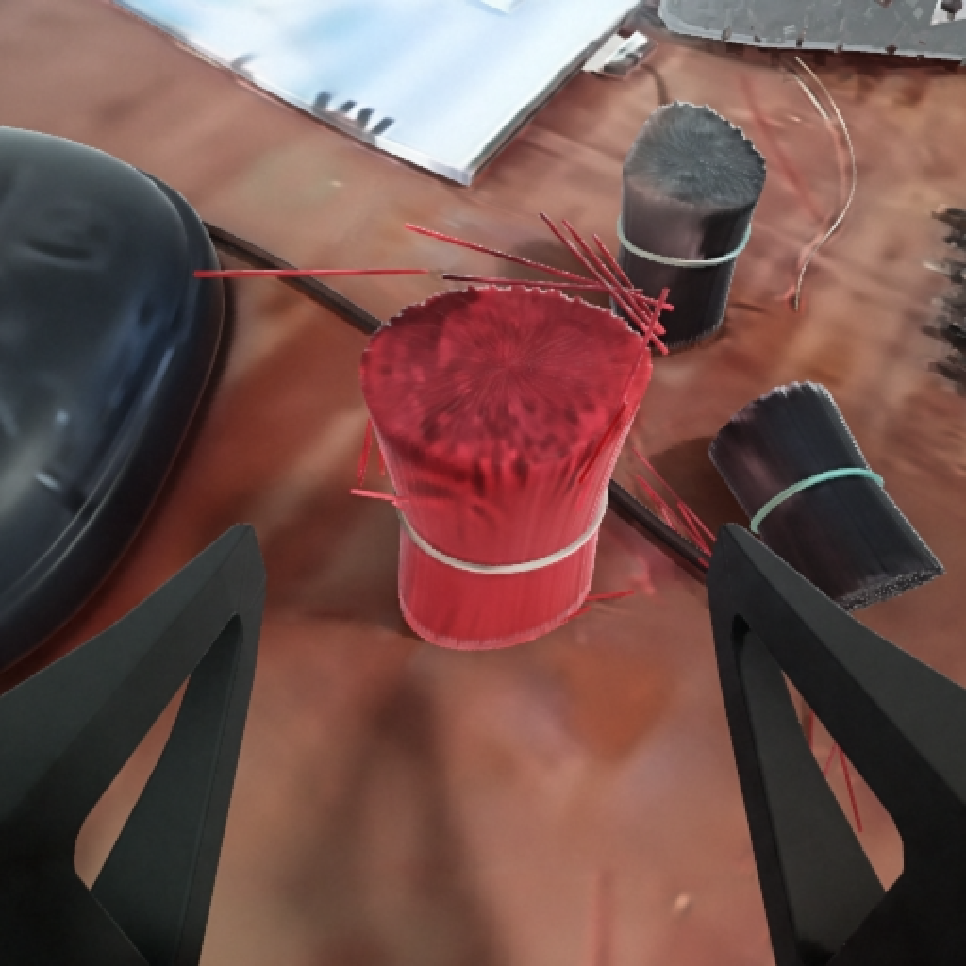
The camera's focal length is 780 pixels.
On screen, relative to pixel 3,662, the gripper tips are higher.
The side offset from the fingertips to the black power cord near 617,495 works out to 1.6 inches right.
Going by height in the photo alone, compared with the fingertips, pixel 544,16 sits higher.
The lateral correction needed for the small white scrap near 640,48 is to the right.
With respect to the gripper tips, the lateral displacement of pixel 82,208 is 4.9 inches left.
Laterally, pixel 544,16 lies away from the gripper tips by 1.1 inches right.
